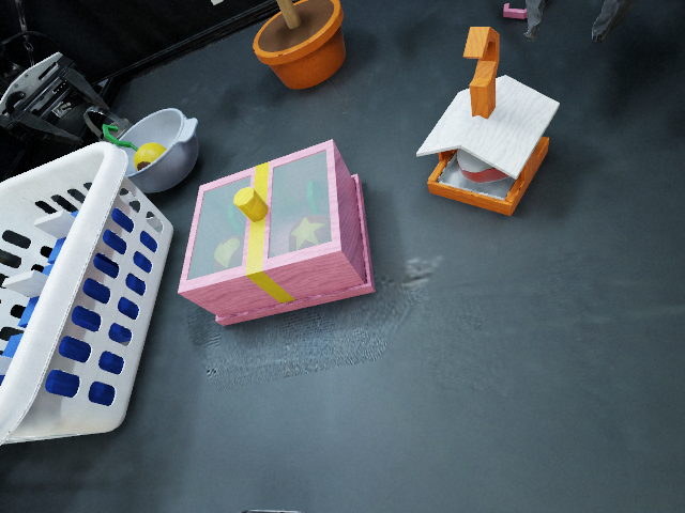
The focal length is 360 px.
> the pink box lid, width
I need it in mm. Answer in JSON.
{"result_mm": 148}
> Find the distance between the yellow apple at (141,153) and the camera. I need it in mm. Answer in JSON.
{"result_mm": 443}
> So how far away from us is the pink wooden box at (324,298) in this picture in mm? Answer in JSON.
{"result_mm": 296}
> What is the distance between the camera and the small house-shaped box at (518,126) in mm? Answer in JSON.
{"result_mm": 252}
